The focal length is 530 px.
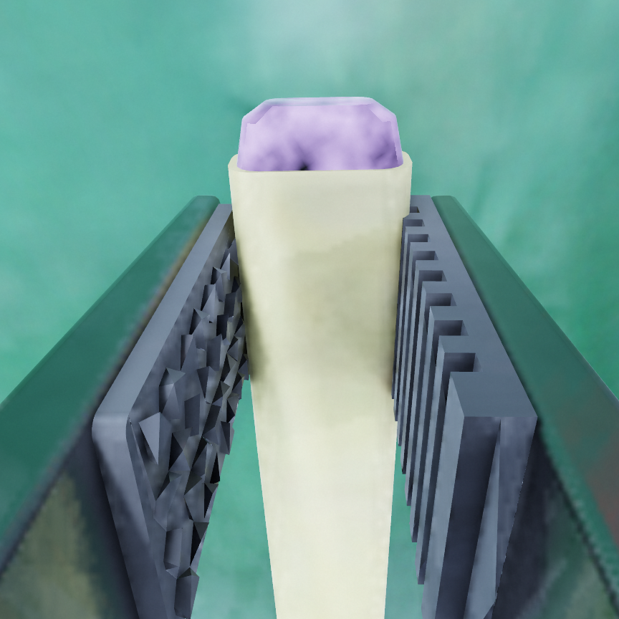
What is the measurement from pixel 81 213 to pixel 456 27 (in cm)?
10.4

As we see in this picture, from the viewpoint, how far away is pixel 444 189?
0.439 feet

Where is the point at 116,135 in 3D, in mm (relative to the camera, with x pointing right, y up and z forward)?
(-47, 43, 129)

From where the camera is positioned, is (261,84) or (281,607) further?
(261,84)

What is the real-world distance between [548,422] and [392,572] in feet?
0.78

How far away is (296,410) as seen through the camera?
2.73 inches

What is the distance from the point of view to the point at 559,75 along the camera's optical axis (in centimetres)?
11.6

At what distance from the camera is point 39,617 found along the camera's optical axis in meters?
0.03

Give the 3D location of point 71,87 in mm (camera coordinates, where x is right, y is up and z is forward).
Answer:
(-55, 52, 123)

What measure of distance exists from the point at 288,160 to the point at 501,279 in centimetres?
2.4

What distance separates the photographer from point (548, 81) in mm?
117

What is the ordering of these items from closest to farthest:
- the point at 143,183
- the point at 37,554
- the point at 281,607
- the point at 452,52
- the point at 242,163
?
1. the point at 37,554
2. the point at 242,163
3. the point at 281,607
4. the point at 452,52
5. the point at 143,183

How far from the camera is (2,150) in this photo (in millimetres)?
133

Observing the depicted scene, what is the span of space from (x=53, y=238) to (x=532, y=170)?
128 millimetres

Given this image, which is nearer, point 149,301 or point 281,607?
point 149,301

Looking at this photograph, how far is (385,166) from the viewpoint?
52mm

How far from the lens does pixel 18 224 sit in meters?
0.14
